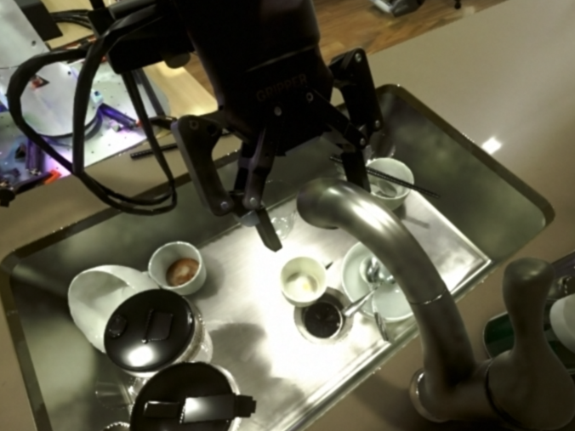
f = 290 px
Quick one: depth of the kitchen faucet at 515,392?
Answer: 15cm
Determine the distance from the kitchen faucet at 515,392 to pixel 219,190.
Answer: 22cm
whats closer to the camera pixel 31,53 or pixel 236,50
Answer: Pixel 236,50
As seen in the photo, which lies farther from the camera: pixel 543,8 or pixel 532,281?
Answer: Pixel 543,8
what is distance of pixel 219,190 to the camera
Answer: 18cm
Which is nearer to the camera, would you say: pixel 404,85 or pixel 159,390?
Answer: Pixel 159,390
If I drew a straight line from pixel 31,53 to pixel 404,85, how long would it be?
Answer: 72cm
